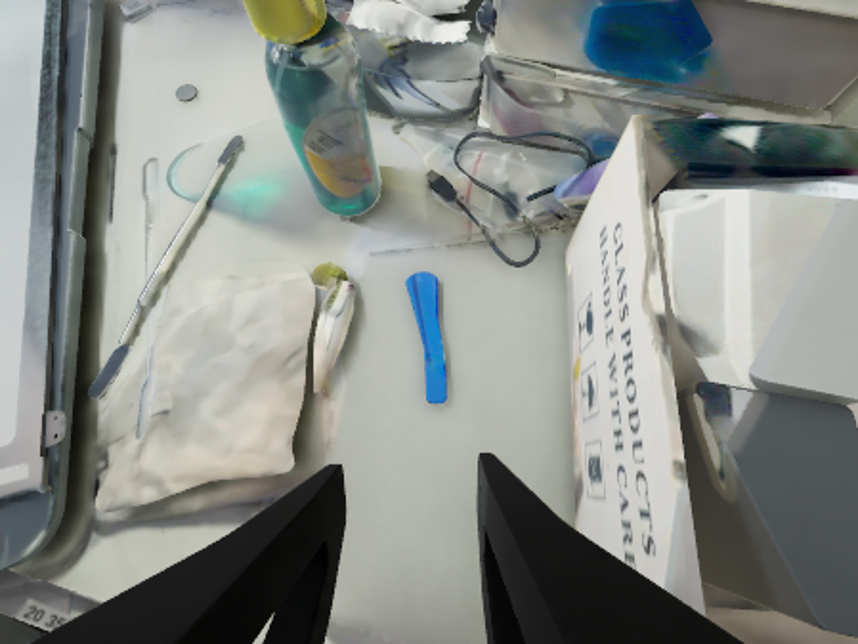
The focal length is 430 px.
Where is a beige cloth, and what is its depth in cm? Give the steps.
Pixel: (262, 312)
Edges: (194, 486), (226, 265)
Size in pixels = sqrt((226 - 194)**2 + (486 - 265)**2) = 223 px
Physical size ~ 11.5 cm
Depth = focal length * physical size / size in pixels = 430 * 11.5 / 223 = 22.2 cm
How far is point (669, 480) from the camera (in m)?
0.112
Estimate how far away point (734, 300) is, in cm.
12.9
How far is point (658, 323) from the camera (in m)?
0.125
